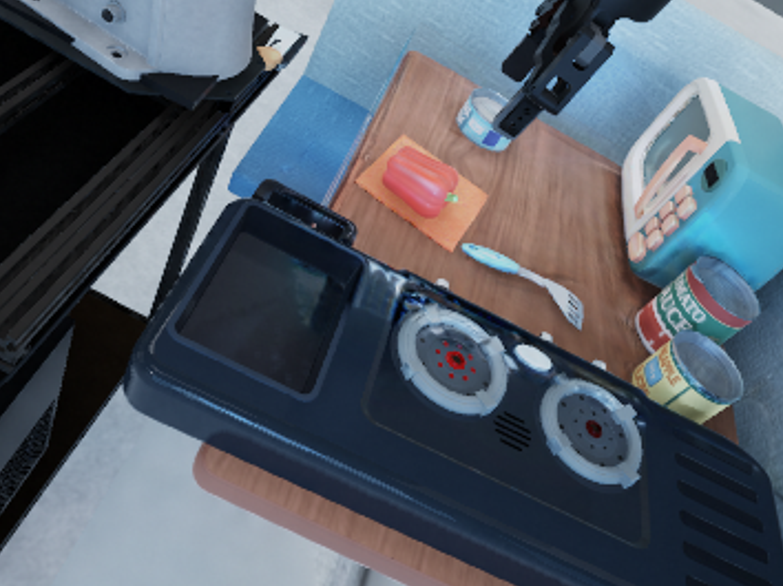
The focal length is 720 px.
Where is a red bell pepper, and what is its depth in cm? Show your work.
Location: (416, 178)
Opposite edges: (387, 167), (455, 201)
Size in the image = sqrt((455 - 387)**2 + (201 - 167)**2) = 76 px
Physical size ~ 6.7 cm
Depth = focal length * physical size / size in the image = 720 * 6.7 / 76 = 63.5 cm
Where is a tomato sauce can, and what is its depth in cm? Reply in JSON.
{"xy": [717, 288], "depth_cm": 64.2}
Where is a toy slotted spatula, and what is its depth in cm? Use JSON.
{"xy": [514, 266], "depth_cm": 64.1}
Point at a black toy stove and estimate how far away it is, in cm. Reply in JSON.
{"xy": [383, 434], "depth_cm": 43.5}
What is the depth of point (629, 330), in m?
0.675
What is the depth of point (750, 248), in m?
0.659
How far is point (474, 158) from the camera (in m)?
0.754
